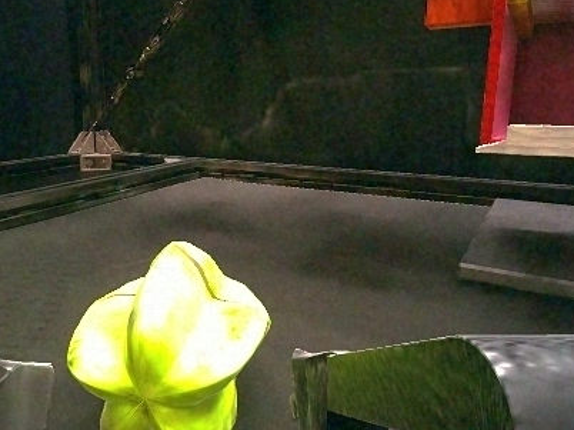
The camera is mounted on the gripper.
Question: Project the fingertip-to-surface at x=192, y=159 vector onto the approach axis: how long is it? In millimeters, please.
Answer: 431 millimeters

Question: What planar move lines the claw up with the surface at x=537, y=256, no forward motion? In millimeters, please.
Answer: 167 millimeters to the right; 12 millimeters up

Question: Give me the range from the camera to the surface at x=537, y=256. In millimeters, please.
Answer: 238 millimeters

